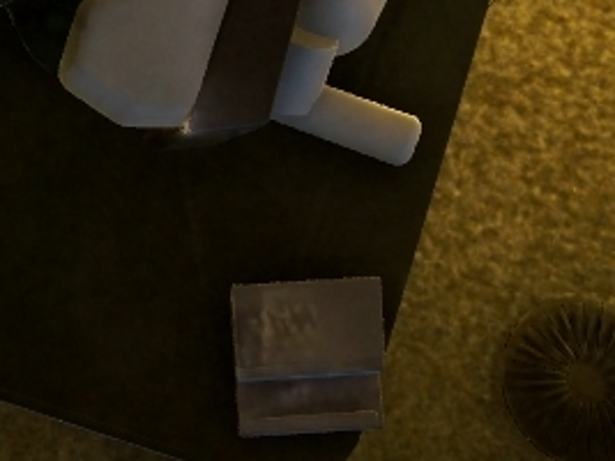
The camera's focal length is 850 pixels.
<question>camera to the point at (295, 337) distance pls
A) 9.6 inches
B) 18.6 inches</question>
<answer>A</answer>
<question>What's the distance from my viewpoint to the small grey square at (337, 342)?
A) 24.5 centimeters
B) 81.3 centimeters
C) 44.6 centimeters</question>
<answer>A</answer>
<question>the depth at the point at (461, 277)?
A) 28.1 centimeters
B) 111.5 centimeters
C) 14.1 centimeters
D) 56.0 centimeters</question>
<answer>B</answer>
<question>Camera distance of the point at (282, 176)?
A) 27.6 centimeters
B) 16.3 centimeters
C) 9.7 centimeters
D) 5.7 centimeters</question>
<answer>A</answer>
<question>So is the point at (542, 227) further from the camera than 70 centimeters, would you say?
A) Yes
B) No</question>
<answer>A</answer>
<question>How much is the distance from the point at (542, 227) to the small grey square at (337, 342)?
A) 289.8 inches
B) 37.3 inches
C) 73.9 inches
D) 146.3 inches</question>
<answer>B</answer>
